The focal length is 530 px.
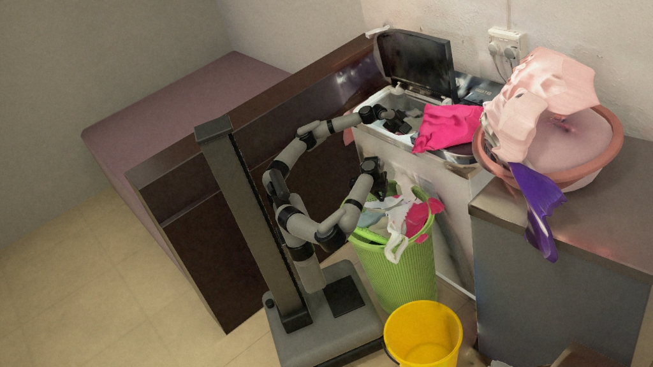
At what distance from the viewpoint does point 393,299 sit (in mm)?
2383

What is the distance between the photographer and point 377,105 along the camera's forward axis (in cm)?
226.1

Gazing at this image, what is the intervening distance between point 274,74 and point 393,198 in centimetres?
191.0

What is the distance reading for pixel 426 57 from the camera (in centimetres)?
224.2

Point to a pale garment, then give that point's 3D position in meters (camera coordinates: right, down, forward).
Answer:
[408,196], at (0.356, 0.057, 2.311)

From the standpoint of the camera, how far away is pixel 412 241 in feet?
6.801

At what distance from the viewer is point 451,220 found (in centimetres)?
223.9

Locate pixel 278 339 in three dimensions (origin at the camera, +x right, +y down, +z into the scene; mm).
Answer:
(-211, 686, 2331)

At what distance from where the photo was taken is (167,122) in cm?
352.7

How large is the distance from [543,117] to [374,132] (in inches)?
32.51

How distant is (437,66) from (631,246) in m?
1.083

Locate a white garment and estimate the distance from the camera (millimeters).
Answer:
(395,226), 1990 millimeters

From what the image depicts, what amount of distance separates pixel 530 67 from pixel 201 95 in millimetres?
2622

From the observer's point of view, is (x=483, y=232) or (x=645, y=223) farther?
(x=483, y=232)

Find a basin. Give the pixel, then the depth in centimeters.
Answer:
[612, 148], 155.5 centimeters

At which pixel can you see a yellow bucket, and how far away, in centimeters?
(429, 337), 233.2 centimeters

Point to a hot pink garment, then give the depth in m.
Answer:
[433, 127], 2.040 m

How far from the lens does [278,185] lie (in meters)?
1.952

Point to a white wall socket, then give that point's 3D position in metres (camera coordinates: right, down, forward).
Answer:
(516, 40), at (0.710, -0.534, 1.986)

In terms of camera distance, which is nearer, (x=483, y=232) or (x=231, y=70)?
(x=483, y=232)

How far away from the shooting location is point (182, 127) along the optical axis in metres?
3.414

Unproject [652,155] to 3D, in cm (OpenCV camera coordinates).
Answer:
(103.4, -8.8, 168.7)

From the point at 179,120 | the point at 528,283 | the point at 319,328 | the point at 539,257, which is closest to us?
the point at 539,257
